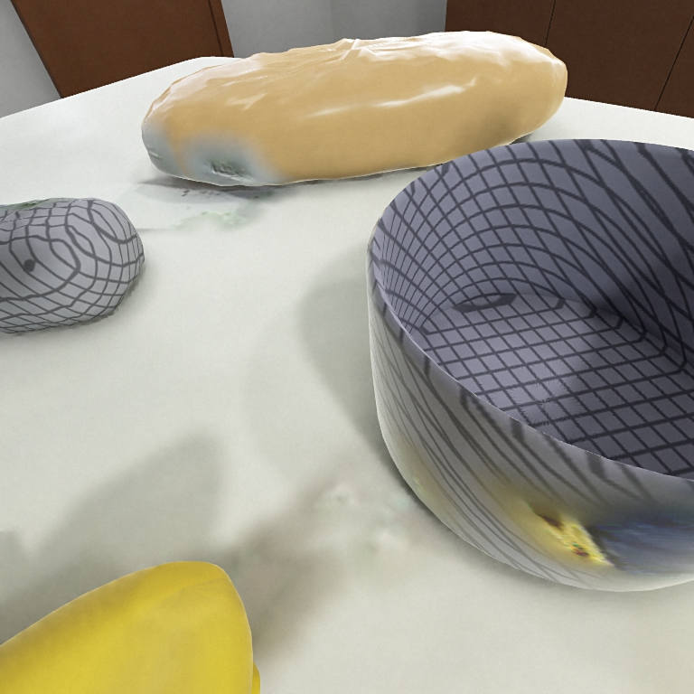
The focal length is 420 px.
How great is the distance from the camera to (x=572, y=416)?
0.415ft

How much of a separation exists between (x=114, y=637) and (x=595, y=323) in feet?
0.53

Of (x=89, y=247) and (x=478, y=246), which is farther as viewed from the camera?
(x=89, y=247)

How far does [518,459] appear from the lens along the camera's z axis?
65 millimetres

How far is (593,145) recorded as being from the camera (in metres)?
0.12

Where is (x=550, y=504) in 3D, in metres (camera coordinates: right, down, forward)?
(0.033, 0.026, 0.069)

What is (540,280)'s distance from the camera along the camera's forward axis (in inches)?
6.11

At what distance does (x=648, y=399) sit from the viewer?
0.420 feet

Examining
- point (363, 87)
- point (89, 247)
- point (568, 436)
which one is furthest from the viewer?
point (363, 87)

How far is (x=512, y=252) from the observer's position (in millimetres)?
148

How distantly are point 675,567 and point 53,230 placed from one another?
0.21 metres

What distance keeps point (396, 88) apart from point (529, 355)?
157 mm

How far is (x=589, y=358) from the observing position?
140 millimetres

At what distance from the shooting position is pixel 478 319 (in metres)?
0.16

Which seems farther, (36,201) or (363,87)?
(363,87)

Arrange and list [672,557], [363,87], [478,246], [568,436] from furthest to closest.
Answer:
[363,87] → [478,246] → [568,436] → [672,557]

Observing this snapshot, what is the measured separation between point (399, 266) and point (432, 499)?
0.206ft

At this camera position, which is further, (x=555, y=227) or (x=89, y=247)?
(x=89, y=247)

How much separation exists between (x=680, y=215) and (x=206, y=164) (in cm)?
21.3

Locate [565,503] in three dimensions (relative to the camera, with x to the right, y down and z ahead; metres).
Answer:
(0.034, 0.025, 0.067)

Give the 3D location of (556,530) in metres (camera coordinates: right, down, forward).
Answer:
(0.036, 0.032, 0.074)

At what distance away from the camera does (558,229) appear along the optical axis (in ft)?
0.46

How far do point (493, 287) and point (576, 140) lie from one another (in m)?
0.05
